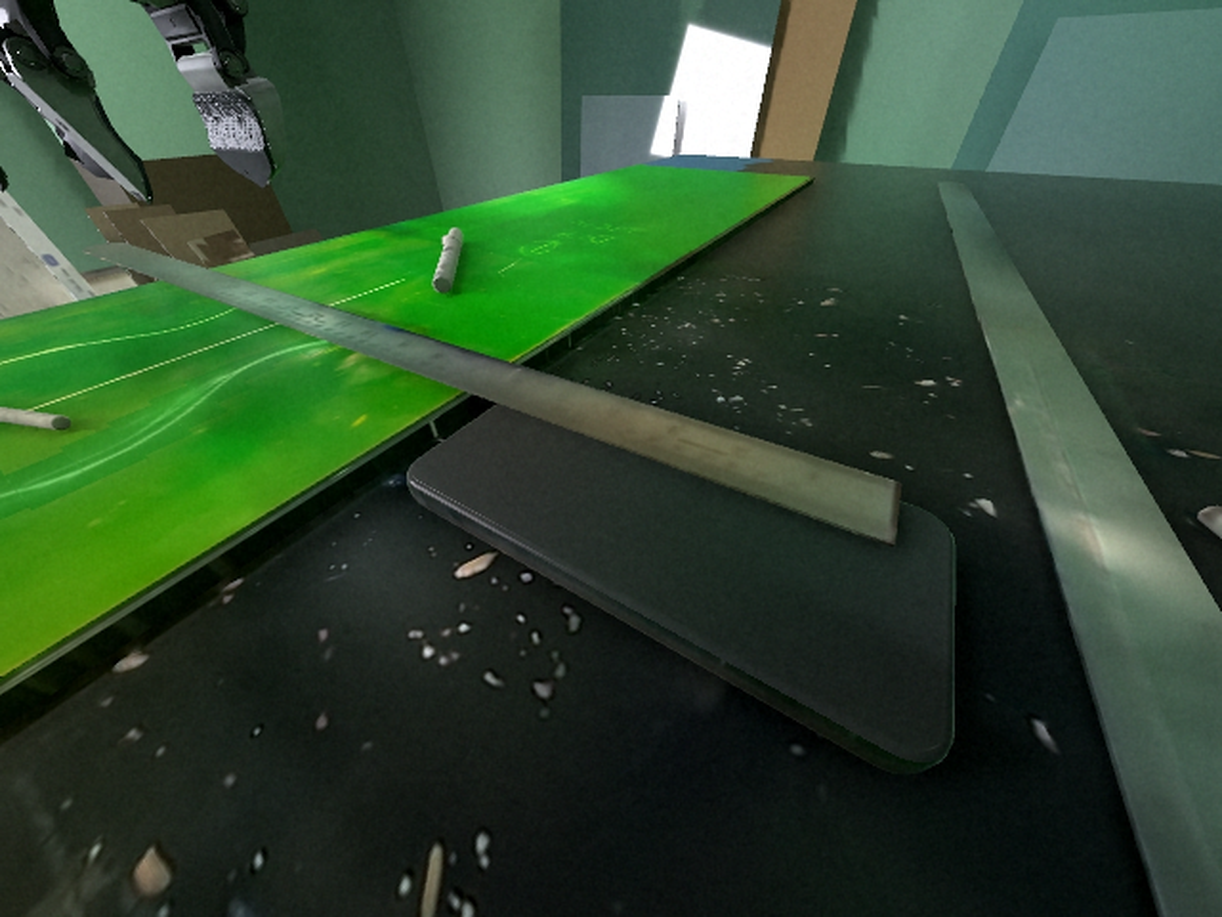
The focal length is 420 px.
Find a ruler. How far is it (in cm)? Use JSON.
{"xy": [575, 411], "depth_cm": 16.8}
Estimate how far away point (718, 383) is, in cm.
20.9
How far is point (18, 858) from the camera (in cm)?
8.1
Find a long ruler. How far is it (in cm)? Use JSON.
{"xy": [1150, 732], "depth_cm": 9.3}
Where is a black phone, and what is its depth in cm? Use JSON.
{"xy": [873, 660], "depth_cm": 9.6}
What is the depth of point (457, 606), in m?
0.12
